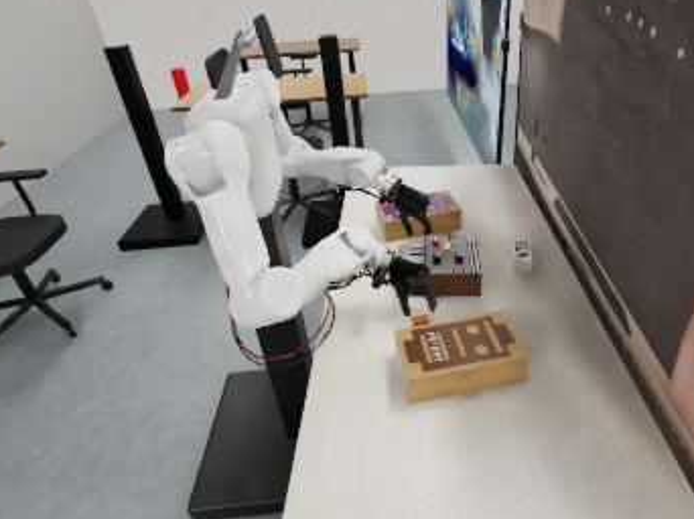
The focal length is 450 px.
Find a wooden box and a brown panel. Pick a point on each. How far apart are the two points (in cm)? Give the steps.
Wooden box: pixel (490, 376), depth ≈ 98.4 cm
Brown panel: pixel (412, 351), depth ≈ 100.2 cm
Difference across the image ≈ 17.3 cm
Depth difference = 100.2 − 98.4 = 1.8 cm
Total distance = √(difference across the image² + depth difference²) = √(17.3² + 1.8²) = 17.4 cm
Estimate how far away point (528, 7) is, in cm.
175.3
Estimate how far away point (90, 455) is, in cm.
171.5
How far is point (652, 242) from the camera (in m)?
0.985
